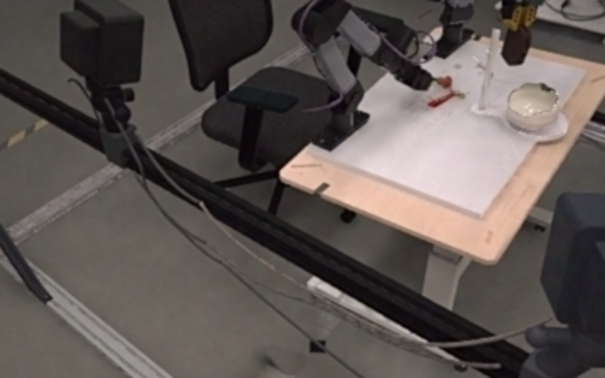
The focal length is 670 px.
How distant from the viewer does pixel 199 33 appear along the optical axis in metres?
2.269

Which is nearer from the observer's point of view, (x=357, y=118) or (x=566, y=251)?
(x=566, y=251)

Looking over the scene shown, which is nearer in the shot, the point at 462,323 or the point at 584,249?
the point at 584,249

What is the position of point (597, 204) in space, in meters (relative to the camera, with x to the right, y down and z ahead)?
(0.304, 0.017, 0.737)

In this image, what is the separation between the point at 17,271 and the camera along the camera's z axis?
224.6cm

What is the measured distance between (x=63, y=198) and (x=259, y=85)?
0.923 metres

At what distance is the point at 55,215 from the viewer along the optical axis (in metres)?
2.580

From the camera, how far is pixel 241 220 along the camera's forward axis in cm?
111.2

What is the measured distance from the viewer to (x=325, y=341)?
2.146 metres

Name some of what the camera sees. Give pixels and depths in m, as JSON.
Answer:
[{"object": "white eggshell bowl", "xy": [537, 99], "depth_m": 1.945}, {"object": "white peg stand", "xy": [490, 112], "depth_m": 1.970}, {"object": "brown zippered coin purse", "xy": [516, 40], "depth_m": 1.840}]

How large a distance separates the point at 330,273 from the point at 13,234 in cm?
185.4

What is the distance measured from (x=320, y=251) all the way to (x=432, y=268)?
87.4 centimetres

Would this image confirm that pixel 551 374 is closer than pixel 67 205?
Yes

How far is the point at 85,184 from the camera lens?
2.707 meters

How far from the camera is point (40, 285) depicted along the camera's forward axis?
7.383 feet

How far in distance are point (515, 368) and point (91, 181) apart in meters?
2.181

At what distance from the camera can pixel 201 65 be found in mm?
2321

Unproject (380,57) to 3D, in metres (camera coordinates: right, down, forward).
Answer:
(0.201, -0.347, 1.809)
